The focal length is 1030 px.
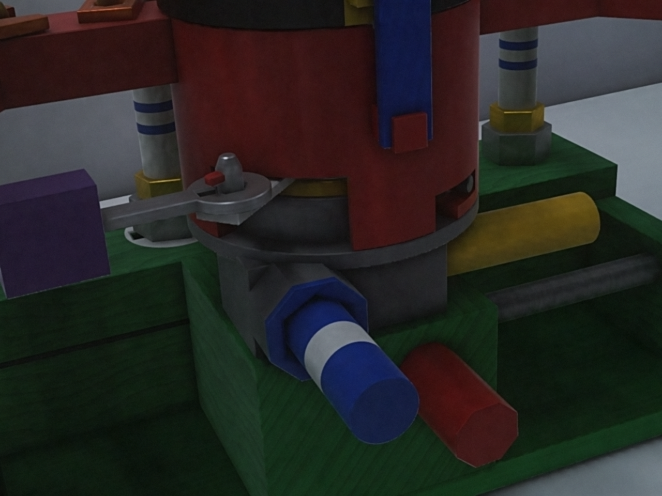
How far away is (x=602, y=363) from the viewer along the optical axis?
34.4 cm

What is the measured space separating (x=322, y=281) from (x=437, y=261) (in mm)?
41

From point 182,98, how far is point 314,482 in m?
0.107

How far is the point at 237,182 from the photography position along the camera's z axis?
0.749ft

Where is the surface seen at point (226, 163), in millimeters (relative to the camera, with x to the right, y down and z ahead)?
(-23, -19, 226)

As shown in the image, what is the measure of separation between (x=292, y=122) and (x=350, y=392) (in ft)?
0.209

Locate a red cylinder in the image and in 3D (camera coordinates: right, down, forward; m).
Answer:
(443, 399), at (0.028, 0.037, 0.253)

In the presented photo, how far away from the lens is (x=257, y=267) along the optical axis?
24.9cm

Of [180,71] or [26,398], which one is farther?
[26,398]

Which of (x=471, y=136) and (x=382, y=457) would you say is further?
(x=382, y=457)

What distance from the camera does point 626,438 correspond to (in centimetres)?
31.6

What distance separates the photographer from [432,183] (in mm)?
248

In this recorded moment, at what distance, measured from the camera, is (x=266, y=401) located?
0.849ft

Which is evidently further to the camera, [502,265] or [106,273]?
[502,265]

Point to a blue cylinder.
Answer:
(332, 334)

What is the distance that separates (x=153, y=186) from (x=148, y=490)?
9.2cm

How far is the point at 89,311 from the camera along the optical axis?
1.009 ft

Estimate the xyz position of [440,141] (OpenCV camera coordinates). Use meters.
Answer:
(0.026, -0.025, 0.246)

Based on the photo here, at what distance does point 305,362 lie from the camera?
0.231 m
